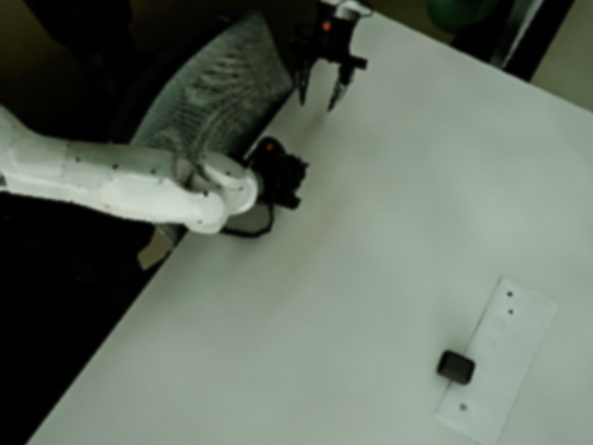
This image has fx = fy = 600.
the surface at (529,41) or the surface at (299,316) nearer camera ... the surface at (299,316)
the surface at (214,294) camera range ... 45.1 inches
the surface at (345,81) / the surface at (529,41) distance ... 56.5 inches
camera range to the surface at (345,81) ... 42.5 inches
